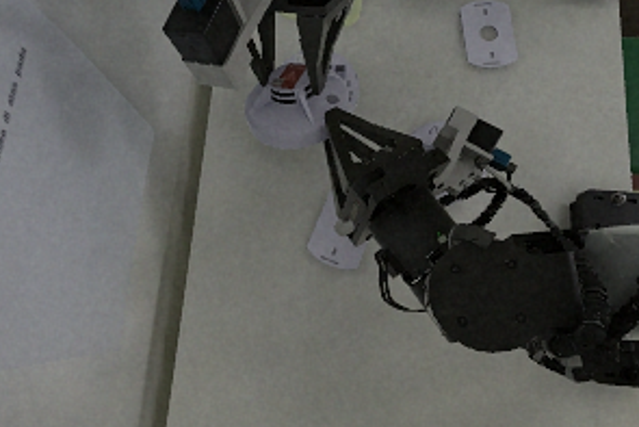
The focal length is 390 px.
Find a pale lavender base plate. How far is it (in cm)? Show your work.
Location: (473, 18)
Edges: (463, 38), (513, 29)
Size in pixels = sqrt((513 - 463)^2 + (38 - 29)^2) = 51 px
Actual size: about 6.2 cm
Distance = focal length * actual size / size in pixels = 390 * 6.2 / 51 = 47.4 cm
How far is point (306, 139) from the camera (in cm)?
32.8
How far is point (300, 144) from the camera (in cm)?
33.1
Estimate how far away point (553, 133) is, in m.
0.455
